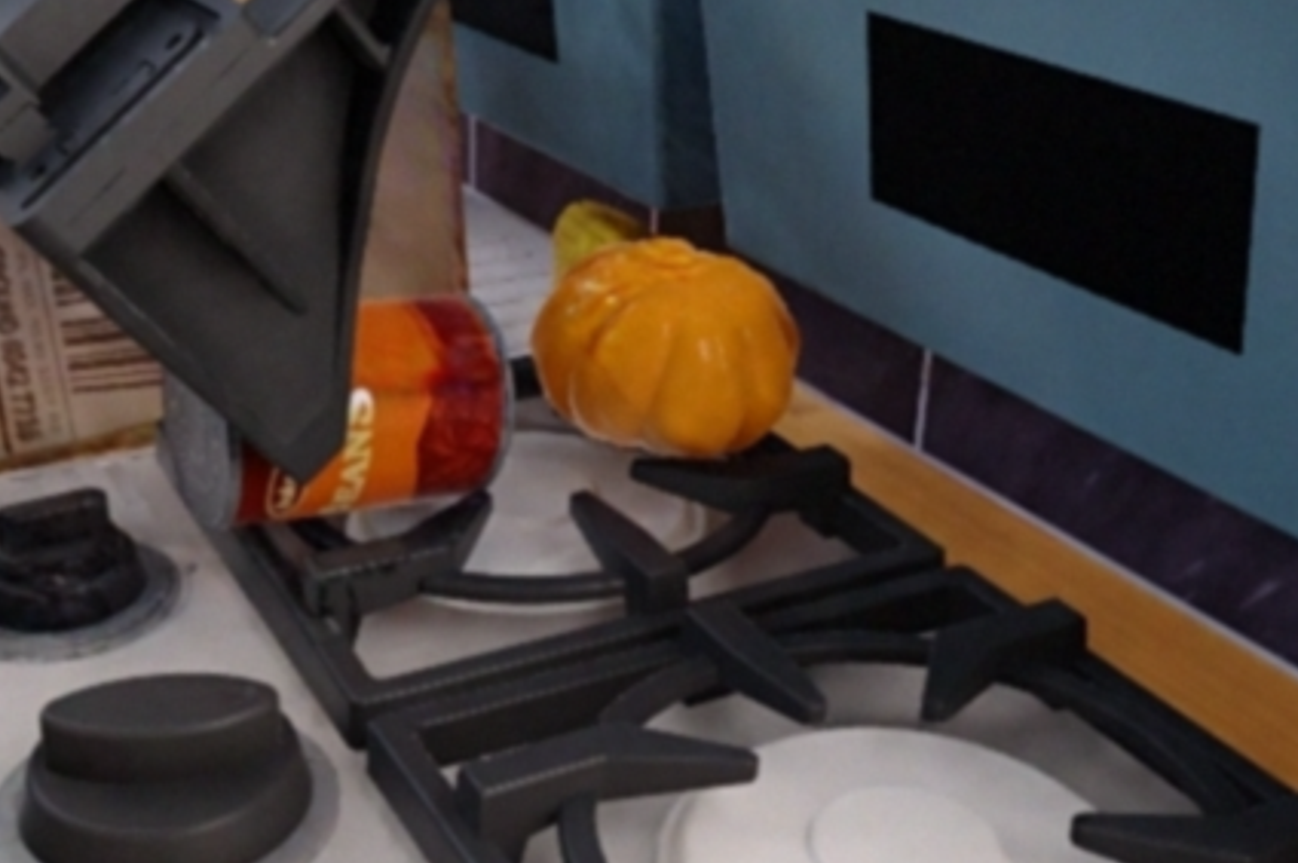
Q1. Please compare the orange toy pumpkin and the stove knob located at (163, 781) and say which is nearer to the camera.
A1. the stove knob

Q2. Does a 1.1 inches opening suffice to grasp the orange toy pumpkin across its width? Return a boolean.
A2. false

